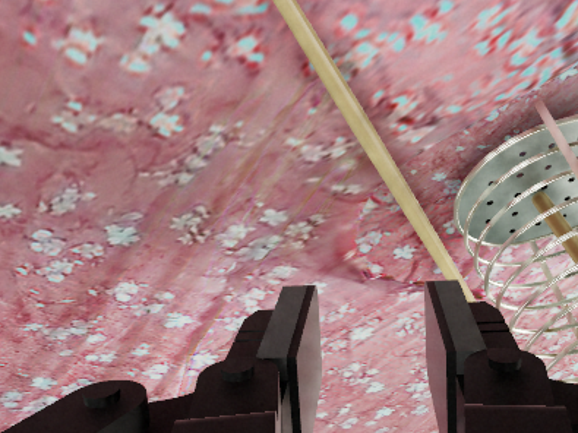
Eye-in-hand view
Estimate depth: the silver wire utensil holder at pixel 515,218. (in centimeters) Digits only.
32
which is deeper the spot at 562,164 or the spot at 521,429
spot at 562,164
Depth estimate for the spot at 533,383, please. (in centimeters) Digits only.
10
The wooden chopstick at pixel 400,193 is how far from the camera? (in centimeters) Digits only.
29
